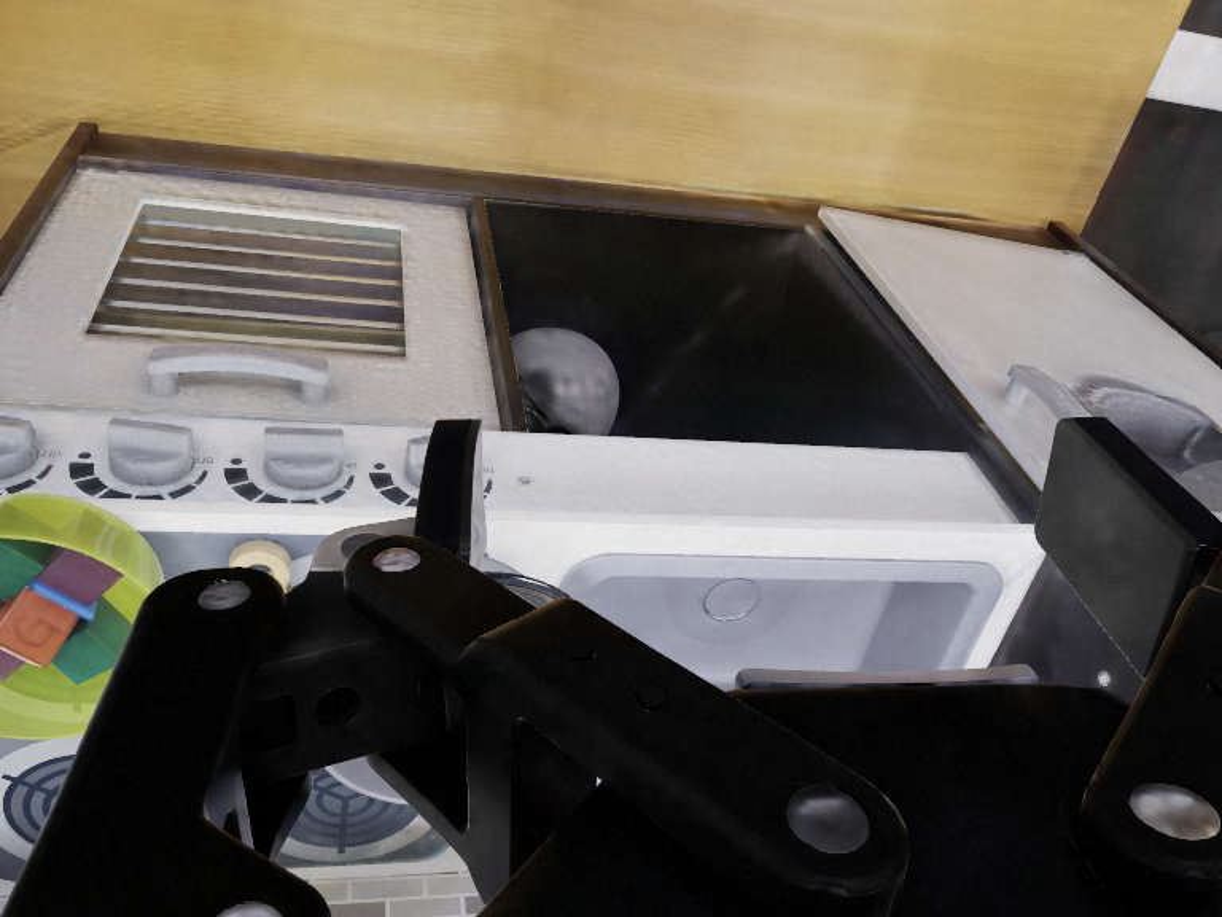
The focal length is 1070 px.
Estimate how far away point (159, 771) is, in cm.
8.6
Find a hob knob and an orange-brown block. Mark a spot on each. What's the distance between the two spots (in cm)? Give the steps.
Hob knob: at (285, 454), depth ≈ 53.6 cm
Orange-brown block: at (35, 639), depth ≈ 45.3 cm
Difference in the image plane ≈ 11.2 cm
Depth difference = 53.6 − 45.3 = 8.3 cm
Total distance = √(difference in the image plane² + depth difference²) = √(11.2² + 8.3²) = 13.9 cm
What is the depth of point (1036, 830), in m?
0.09
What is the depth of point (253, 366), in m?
0.58
